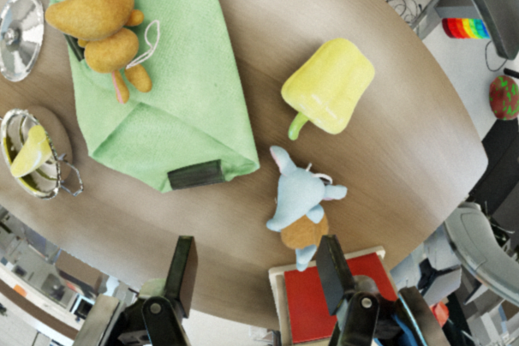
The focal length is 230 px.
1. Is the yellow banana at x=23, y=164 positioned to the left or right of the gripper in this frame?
Left.
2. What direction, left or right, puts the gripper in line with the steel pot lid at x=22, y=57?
Left.
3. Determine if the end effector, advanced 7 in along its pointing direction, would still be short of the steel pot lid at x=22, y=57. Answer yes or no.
No.
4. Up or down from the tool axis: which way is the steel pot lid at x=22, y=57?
Up.
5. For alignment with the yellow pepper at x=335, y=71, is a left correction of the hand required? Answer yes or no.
No.
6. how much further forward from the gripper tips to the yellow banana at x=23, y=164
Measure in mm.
55 mm.
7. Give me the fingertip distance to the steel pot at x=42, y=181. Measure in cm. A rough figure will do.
25 cm.
